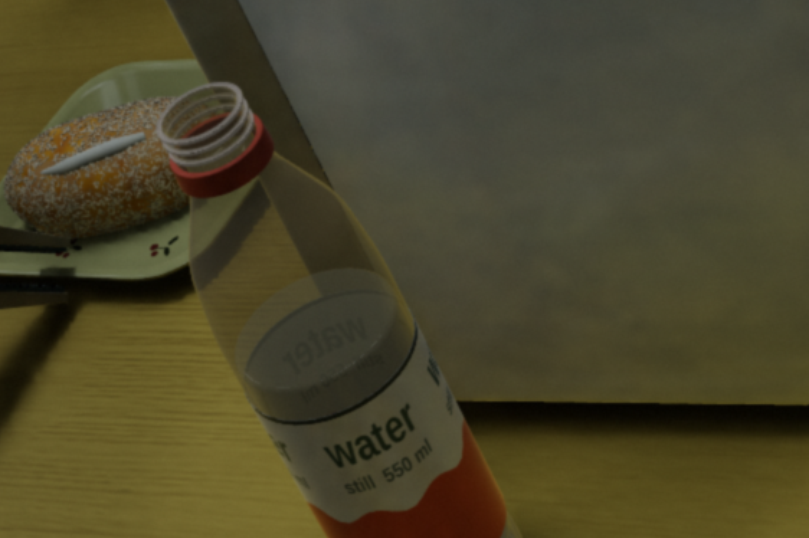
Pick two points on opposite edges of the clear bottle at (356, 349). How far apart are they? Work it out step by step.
Physical span ≈ 5.7 cm
Opposite edges: (251, 405), (414, 319)
Span in pixels = √((414 − 251)² + (405 − 319)²) = 184 px
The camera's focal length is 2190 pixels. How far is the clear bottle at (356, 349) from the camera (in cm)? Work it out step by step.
Depth = focal length × physical span ÷ span in pixels = 2190 × 5.7 ÷ 184 = 67.8 cm
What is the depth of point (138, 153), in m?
0.987
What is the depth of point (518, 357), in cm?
77.4
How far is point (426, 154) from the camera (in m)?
0.720
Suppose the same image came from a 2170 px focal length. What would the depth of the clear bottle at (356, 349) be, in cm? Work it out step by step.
Depth = focal length × physical span ÷ span in pixels = 2170 × 5.7 ÷ 184 = 67.2 cm
